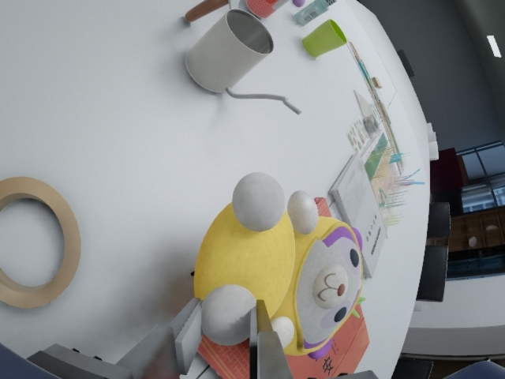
the grey book at (x=360, y=196) horizontal side vs hand:
right
the white cylindrical container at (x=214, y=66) fingertip range:
10 inches
the grey book at (x=360, y=196) depth along approach from the gripper tips:
14 inches
